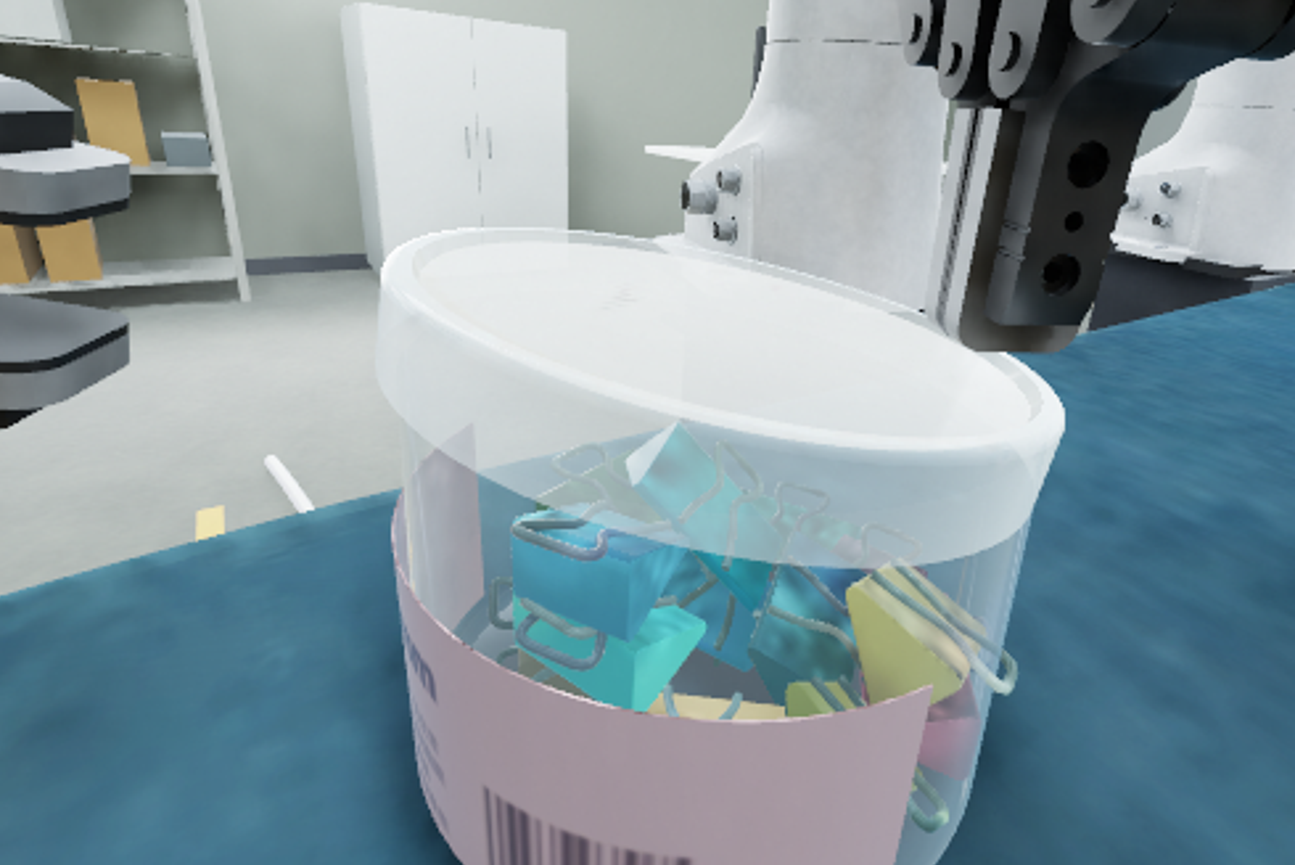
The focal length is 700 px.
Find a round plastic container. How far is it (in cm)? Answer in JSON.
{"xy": [662, 728], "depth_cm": 7.4}
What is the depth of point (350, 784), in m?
0.111
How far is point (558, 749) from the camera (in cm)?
7.8
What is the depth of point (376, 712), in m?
0.124
